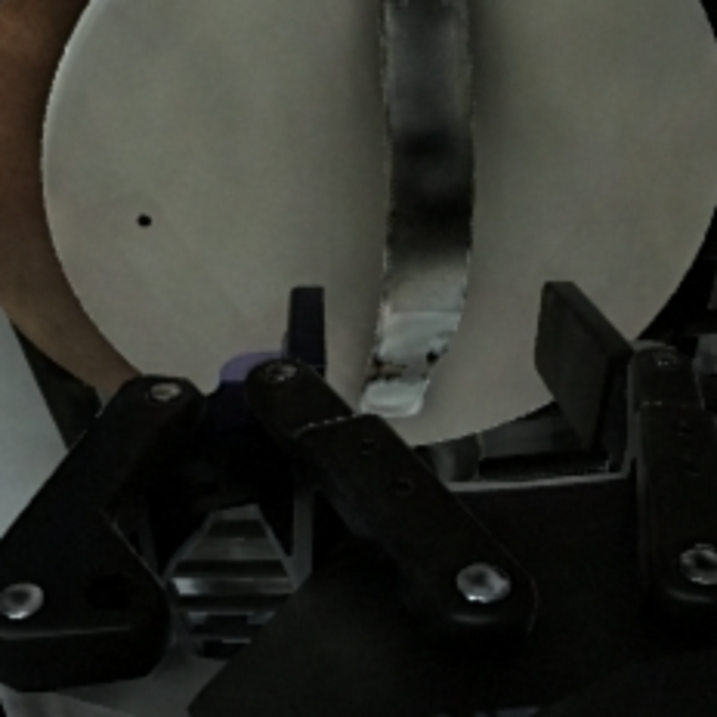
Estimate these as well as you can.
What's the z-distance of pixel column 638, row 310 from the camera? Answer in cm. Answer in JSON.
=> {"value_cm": 24.8}
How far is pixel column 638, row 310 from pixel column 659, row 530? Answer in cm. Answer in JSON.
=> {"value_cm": 17.8}
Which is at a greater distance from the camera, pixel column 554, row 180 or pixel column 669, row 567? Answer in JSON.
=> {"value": "pixel column 554, row 180"}
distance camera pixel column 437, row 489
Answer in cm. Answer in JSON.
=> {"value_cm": 9.0}
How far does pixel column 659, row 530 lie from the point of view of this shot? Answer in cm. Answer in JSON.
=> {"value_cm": 8.4}
